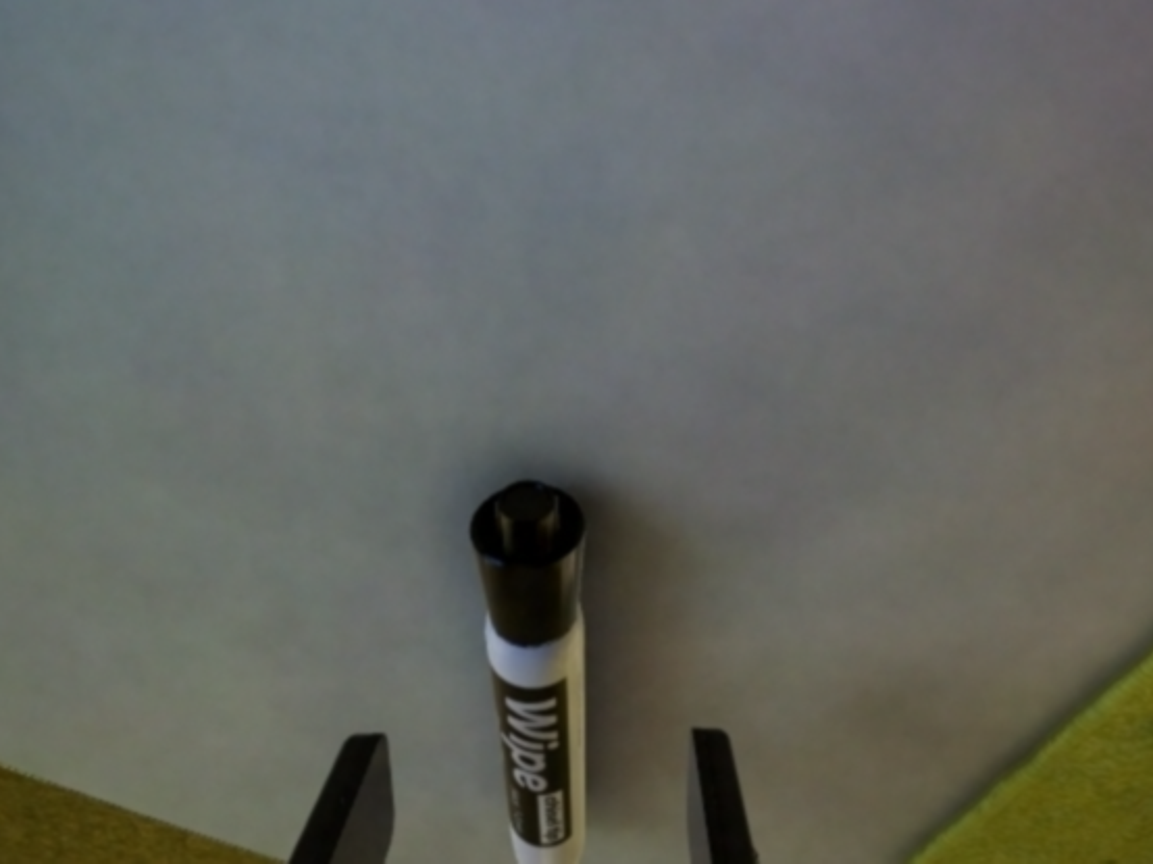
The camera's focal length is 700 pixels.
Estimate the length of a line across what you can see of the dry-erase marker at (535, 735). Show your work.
True span ≈ 1.8 cm
Edges: (499, 737), (584, 733)
Apparent span = √((584 - 499)² + (737 - 733)²) = 85 px
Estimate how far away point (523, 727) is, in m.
0.136
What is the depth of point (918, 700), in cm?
16.4
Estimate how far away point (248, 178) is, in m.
0.096
